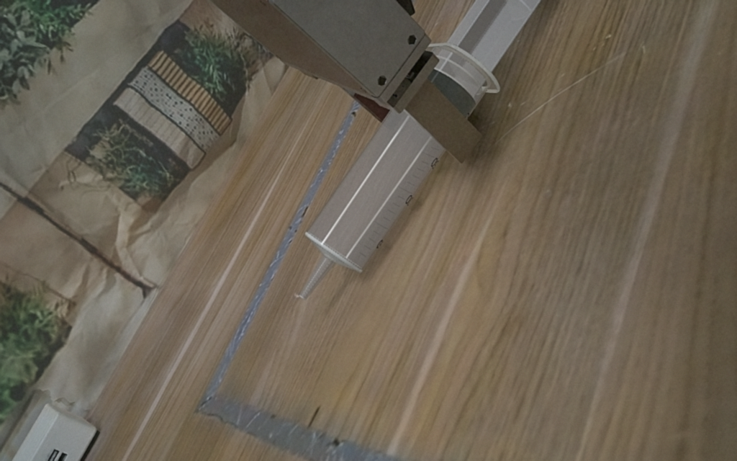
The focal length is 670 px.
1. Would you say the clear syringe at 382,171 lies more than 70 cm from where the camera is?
nope
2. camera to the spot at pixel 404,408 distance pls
around 36.1 cm
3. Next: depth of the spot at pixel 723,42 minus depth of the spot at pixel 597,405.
around 6.0 cm
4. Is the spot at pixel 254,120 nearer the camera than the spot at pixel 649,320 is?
nope
